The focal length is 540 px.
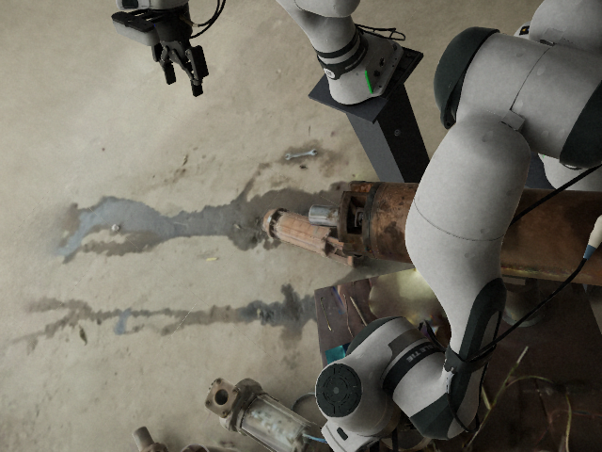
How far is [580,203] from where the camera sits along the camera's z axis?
2.367 feet

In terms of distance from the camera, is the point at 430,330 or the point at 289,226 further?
the point at 289,226

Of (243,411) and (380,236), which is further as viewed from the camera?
(243,411)

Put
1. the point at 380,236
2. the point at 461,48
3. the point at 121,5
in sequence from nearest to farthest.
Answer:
the point at 461,48, the point at 380,236, the point at 121,5

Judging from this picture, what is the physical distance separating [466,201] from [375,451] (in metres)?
0.47

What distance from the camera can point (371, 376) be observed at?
715 mm

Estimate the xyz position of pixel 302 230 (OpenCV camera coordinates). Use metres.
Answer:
(0.005, 0.016, 2.061)

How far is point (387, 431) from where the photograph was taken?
811 mm

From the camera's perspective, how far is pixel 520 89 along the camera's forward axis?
0.56 m

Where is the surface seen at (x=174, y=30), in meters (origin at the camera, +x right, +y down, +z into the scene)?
(-0.237, -0.366, 1.010)

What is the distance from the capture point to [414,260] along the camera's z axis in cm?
63.6

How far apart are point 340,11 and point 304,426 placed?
4.019ft

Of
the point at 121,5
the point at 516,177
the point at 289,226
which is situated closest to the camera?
the point at 516,177

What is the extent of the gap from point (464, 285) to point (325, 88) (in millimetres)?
1018

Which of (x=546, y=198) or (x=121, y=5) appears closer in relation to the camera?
(x=546, y=198)

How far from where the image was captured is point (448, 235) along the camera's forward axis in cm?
58.5

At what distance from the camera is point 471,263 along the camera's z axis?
595mm

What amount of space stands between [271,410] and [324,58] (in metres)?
1.11

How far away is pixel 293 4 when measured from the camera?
3.861 ft

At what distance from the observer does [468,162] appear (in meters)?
0.55

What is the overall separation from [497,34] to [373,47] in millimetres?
793

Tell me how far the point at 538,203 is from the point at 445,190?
178 mm

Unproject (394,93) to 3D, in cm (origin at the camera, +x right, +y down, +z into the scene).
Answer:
(24.6, -34.8, 141.7)
